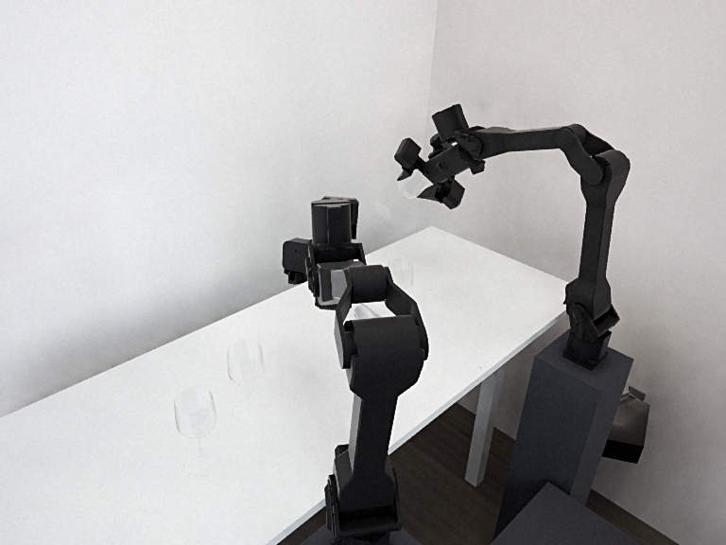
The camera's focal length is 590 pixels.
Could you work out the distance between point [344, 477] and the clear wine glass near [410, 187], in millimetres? The 3D distance between point [344, 477] and the clear wine glass near [410, 187] comes to 787 mm.
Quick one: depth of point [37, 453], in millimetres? The distance between the lens and point [37, 453] is 916 mm.
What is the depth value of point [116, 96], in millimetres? Seen from the camera, point [116, 96] lies at a depth of 1100 mm.
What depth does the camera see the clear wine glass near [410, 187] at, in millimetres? The distance from the camera to the clear wine glass near [410, 187] is 1348 mm.
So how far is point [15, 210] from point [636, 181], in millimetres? From point [15, 210] to point [636, 181] it is 1308 mm.
